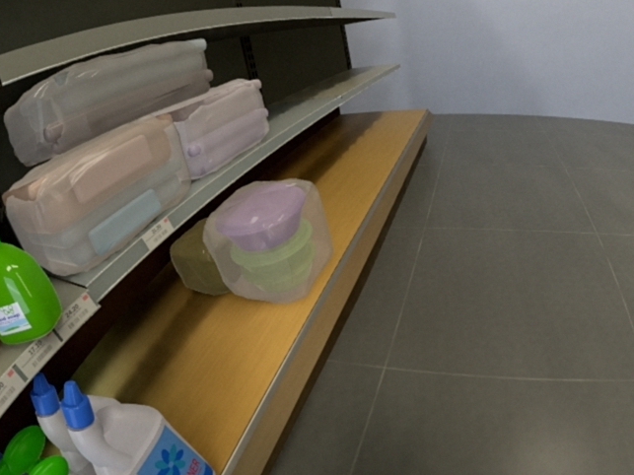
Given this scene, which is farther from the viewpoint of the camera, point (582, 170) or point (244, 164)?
point (582, 170)

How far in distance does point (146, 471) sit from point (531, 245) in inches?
43.36

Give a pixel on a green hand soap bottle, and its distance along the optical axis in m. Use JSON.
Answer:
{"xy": [9, 314], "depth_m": 0.282}

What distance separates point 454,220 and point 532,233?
0.912 feet

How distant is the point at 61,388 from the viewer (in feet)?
2.187

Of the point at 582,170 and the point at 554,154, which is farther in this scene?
the point at 554,154

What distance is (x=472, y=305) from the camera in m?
0.848

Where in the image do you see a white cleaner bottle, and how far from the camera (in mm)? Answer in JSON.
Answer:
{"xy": [152, 466], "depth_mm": 339}

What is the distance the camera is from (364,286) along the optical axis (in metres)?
1.018

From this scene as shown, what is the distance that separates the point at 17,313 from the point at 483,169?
1.676 meters

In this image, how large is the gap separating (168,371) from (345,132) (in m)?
1.384

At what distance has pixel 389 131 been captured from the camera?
1.604 metres

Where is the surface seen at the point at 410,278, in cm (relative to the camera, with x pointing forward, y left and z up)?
(100.0, -25.9, -11.3)

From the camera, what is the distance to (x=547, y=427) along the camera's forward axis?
0.522 meters

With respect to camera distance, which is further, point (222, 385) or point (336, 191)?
point (336, 191)

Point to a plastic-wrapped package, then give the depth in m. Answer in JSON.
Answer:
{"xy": [137, 79], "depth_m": 0.434}

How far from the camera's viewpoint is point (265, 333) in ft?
2.232

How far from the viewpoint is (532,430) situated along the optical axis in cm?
52.9

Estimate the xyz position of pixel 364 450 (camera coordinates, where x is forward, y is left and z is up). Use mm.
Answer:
(598, -79, -391)

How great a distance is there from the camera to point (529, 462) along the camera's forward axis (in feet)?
1.568

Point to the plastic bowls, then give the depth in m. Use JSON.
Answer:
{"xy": [251, 236], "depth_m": 0.639}
